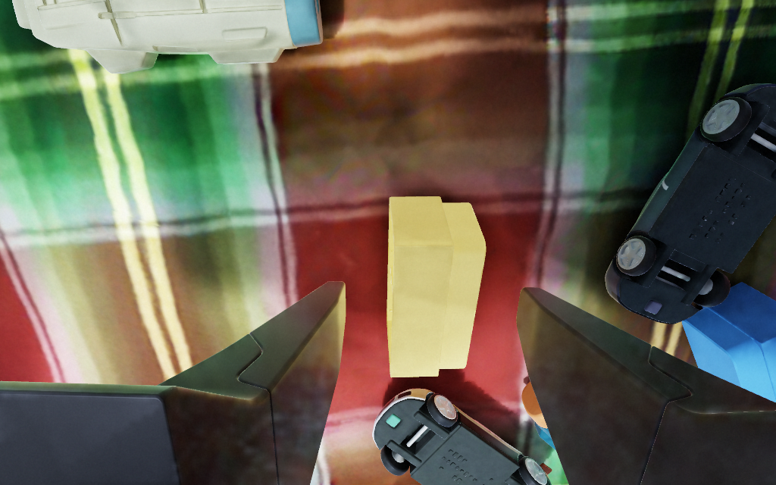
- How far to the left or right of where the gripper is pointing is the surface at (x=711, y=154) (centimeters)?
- The lateral shift required before the jaws line up with the surface at (x=711, y=154) is 6.3 cm to the right.
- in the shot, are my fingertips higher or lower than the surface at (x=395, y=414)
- In the shot, the fingertips appear higher than the surface at (x=395, y=414).
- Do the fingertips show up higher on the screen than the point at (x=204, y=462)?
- Yes.
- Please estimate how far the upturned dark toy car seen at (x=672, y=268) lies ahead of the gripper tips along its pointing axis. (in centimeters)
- Looking down the gripper's axis, the fingertips are behind the upturned dark toy car seen at (x=672, y=268) by 1.0 cm.
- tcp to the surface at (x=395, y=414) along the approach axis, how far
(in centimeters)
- The axial distance from the jaws to the surface at (x=395, y=414) is 1.1 cm.
